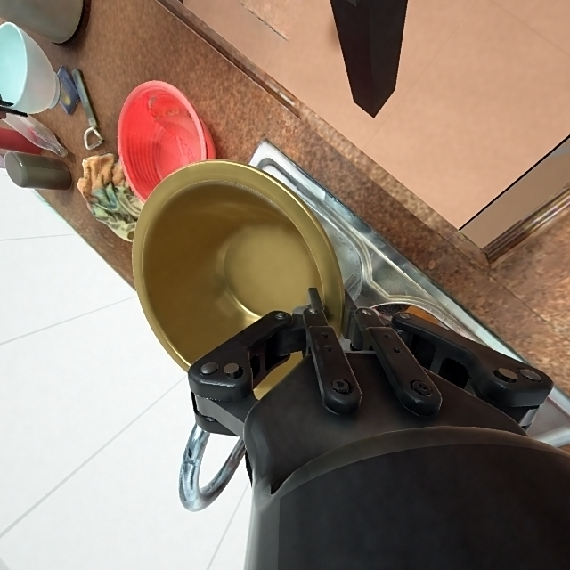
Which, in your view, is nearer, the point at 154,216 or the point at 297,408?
the point at 297,408

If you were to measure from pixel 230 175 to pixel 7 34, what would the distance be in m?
0.599

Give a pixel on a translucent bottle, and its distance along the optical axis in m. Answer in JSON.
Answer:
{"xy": [38, 136], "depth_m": 0.610}

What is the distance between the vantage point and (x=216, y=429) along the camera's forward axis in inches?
3.29

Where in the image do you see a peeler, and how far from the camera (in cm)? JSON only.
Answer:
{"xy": [77, 77], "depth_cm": 55.0}

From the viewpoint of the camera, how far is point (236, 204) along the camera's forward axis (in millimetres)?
213

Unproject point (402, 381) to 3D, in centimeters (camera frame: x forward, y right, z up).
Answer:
(7.2, 3.8, -3.1)

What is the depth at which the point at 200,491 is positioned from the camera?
255 millimetres

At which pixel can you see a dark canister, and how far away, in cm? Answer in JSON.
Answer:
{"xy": [57, 175], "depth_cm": 64.5}

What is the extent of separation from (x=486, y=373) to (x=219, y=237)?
9.45 inches

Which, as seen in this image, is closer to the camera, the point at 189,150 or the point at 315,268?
the point at 315,268

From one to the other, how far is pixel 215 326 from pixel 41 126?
2.790ft

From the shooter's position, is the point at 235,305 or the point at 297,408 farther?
the point at 235,305

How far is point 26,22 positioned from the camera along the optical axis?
0.469m

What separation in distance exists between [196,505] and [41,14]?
3.014 feet

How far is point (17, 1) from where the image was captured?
430mm

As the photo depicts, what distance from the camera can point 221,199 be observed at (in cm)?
20.3

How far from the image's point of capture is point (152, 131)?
514 millimetres

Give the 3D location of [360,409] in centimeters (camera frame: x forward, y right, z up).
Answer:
(6.9, 2.3, -3.8)

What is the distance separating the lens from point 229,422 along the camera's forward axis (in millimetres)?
76
